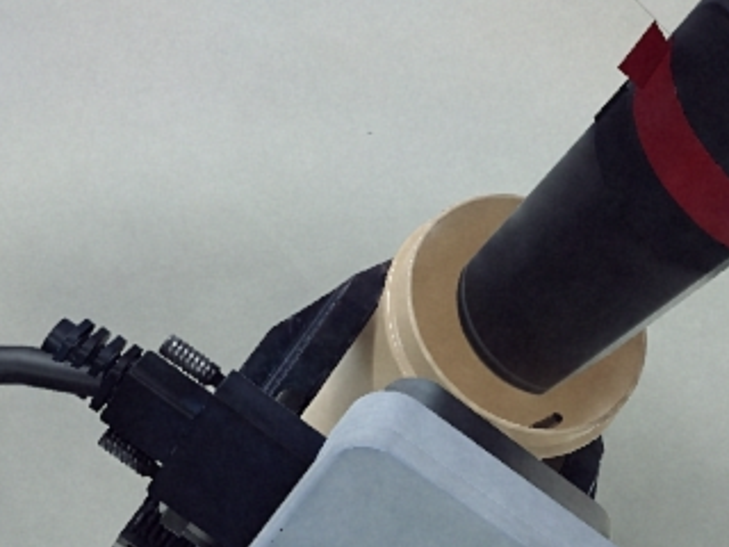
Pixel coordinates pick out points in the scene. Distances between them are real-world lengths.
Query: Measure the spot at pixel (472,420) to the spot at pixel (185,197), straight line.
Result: 355 mm
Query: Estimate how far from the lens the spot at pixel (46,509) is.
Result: 357 mm
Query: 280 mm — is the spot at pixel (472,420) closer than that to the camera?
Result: yes
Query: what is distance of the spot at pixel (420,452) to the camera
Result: 135 mm
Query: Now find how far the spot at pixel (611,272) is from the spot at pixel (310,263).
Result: 282 mm
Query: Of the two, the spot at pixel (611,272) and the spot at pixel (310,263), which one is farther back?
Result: the spot at pixel (310,263)
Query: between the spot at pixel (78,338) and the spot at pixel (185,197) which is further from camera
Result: the spot at pixel (185,197)
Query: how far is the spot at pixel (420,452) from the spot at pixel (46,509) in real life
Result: 253 mm
